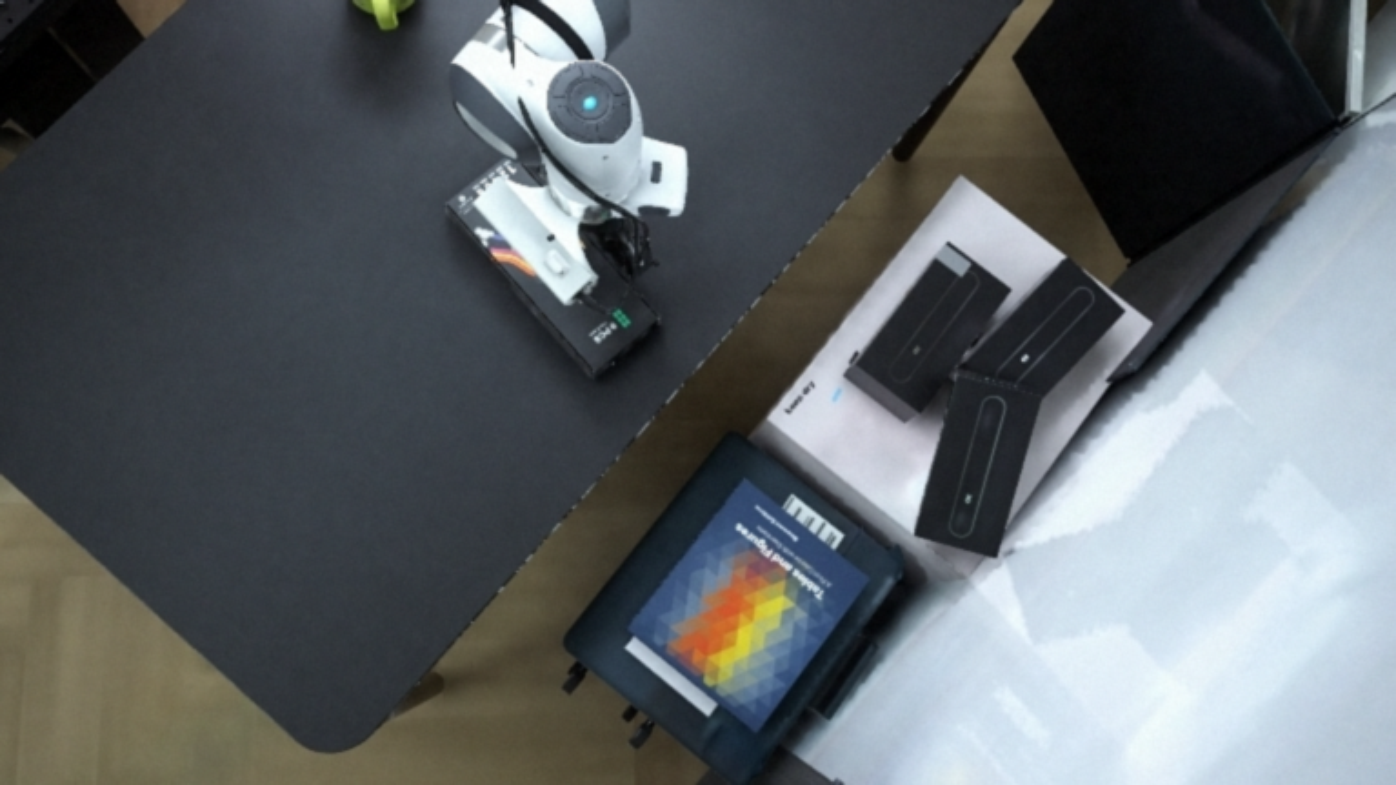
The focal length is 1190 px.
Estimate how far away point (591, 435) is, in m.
1.267
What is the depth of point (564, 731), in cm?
192.9
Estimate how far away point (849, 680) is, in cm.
150.7
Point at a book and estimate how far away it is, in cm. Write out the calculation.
Position in the image: (784, 582)
Edge pixels: (690, 681), (809, 530)
Size in the image = sqrt((809 - 690)^2 + (681 - 530)^2) = 192 px
Actual size ≈ 23.7 cm
Depth = focal length * actual size / size in the image = 1190 * 23.7 / 192 = 146.9 cm
